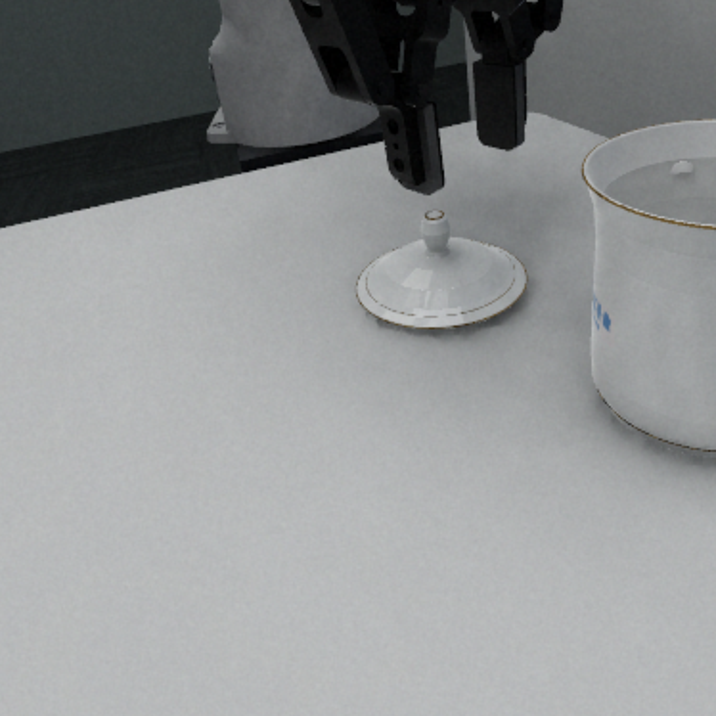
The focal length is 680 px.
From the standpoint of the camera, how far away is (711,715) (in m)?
0.185

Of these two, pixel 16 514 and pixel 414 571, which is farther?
pixel 16 514

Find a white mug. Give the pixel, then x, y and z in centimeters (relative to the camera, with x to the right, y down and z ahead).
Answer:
[703, 328], at (10.8, -1.0, 21.3)

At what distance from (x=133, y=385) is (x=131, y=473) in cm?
6.0

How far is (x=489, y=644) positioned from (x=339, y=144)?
0.467 m

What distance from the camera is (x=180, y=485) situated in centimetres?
27.5

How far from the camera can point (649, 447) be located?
0.257 meters

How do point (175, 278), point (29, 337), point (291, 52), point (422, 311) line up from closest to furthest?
1. point (422, 311)
2. point (29, 337)
3. point (175, 278)
4. point (291, 52)

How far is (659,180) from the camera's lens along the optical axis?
10.21 inches

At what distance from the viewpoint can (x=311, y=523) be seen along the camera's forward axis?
25.1 centimetres

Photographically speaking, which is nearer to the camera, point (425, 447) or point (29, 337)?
point (425, 447)

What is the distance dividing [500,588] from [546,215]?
0.260 meters

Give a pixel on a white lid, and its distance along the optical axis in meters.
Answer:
[443, 295], 0.332 meters

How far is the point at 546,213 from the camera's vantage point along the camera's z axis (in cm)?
41.6

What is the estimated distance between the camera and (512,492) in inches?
9.82

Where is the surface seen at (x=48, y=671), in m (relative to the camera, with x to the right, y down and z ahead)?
(-0.094, 0.094, 0.221)

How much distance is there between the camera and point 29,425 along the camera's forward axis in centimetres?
31.8

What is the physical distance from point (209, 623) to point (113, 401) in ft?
0.442

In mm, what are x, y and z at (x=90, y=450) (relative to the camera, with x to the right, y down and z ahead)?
(-114, 38, 298)
